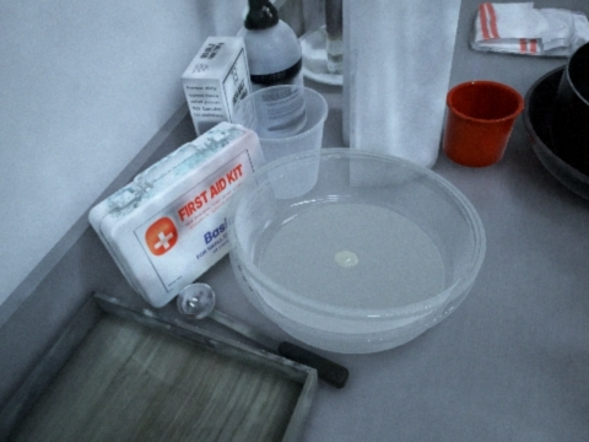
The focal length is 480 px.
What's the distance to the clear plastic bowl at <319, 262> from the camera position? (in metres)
0.533 metres.
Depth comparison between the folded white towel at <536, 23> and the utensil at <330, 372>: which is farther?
The folded white towel.
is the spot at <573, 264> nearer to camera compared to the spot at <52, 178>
No.
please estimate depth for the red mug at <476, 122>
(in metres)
0.599 metres.
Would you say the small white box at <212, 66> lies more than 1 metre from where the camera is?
No.
